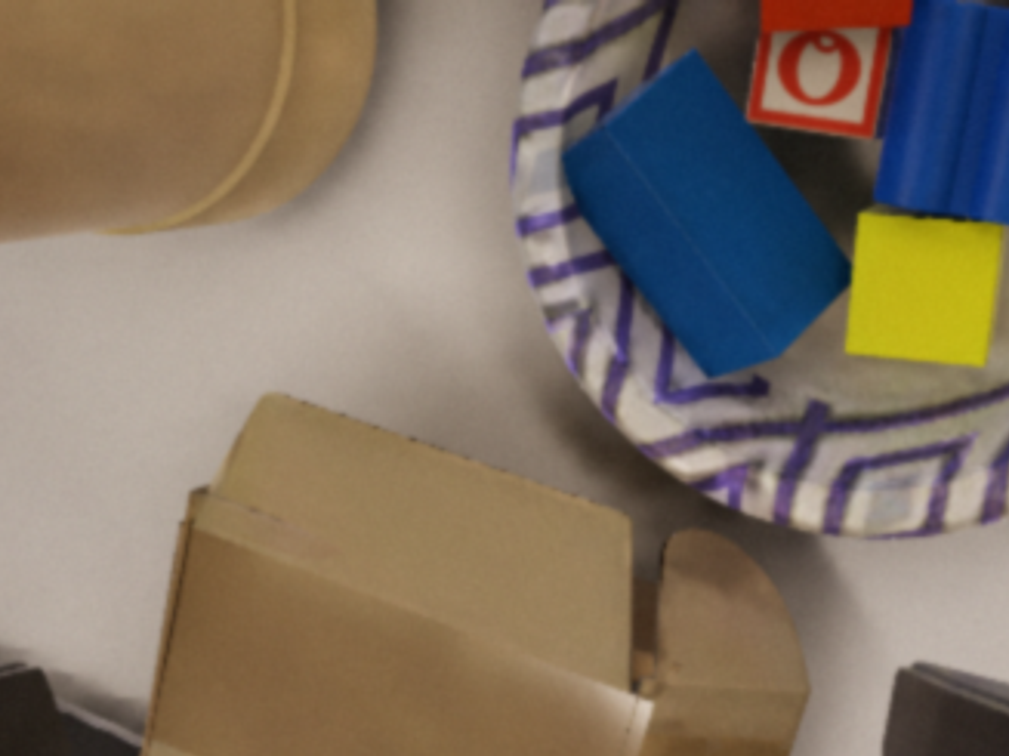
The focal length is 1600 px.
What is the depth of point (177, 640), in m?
0.387
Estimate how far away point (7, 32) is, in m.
0.247
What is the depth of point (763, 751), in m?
0.369
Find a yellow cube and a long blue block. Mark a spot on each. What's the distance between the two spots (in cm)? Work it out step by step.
Yellow cube: pixel (930, 270), depth ≈ 32.5 cm
Long blue block: pixel (720, 232), depth ≈ 32.5 cm
Offset in the image plane ≈ 4.3 cm
Depth offset = 32.5 - 32.5 = 0.0 cm
Distance = √(offset in the image plane² + depth offset²) = √(4.3² + 0.0²) = 4.3 cm
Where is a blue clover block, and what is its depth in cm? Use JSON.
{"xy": [973, 155], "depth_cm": 31.4}
